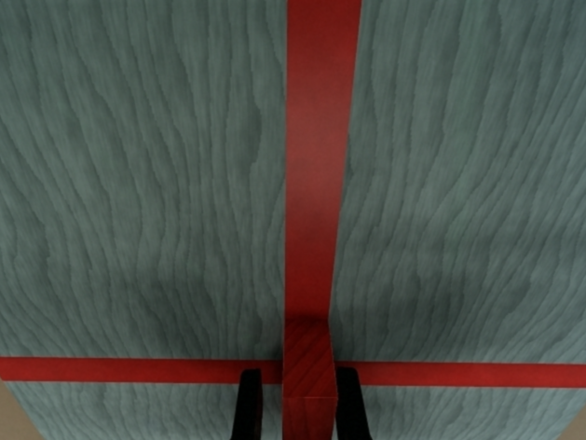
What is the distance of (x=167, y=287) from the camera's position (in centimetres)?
9.6

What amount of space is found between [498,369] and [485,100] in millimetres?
98

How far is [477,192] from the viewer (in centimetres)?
8.1

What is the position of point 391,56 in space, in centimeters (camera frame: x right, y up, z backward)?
(2.0, 3.3, -6.5)

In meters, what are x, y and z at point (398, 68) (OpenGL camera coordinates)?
(0.022, 0.031, -0.067)

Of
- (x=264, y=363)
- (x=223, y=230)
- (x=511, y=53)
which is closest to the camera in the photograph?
(x=511, y=53)

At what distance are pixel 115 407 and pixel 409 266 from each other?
126 millimetres

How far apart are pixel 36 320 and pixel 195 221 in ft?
0.222

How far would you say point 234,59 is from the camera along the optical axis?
66mm

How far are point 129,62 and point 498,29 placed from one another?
7.4 centimetres

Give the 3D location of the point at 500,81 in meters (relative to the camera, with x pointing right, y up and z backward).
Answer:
(0.044, 0.029, -0.068)

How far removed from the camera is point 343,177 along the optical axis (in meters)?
0.079

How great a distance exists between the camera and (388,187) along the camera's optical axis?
0.080 metres

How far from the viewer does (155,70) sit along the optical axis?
0.218 feet

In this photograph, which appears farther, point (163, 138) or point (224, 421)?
point (224, 421)

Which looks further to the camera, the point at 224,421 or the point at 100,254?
the point at 224,421

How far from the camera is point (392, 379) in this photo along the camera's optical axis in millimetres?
119

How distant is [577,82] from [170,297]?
0.376 feet

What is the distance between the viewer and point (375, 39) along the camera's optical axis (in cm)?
6.4

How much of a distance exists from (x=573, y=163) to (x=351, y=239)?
55 mm

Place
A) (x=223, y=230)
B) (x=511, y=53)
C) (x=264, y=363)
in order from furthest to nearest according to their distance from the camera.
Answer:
1. (x=264, y=363)
2. (x=223, y=230)
3. (x=511, y=53)

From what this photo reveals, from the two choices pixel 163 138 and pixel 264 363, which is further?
pixel 264 363

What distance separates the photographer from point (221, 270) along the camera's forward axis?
0.093 meters
